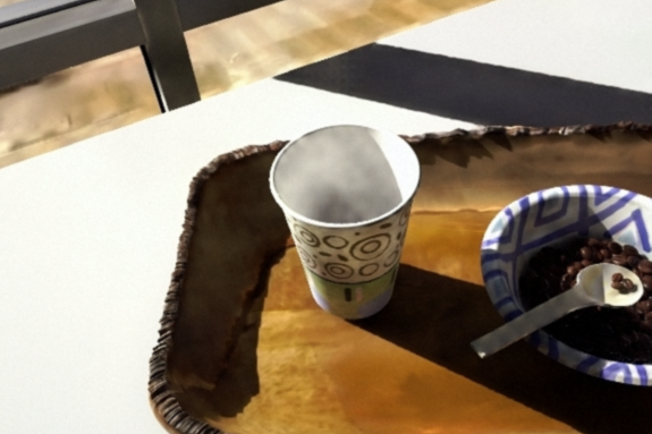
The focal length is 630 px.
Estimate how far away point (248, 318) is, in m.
0.438
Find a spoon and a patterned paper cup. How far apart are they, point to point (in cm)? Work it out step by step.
Spoon: pixel (586, 291), depth ≈ 40.8 cm
Patterned paper cup: pixel (350, 178), depth ≈ 42.5 cm
Difference in the image plane ≈ 16.8 cm
Depth difference = 42.5 - 40.8 = 1.7 cm
Total distance = √(difference in the image plane² + depth difference²) = √(16.8² + 1.7²) = 16.9 cm
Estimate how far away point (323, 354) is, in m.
0.412
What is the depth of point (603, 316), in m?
0.398
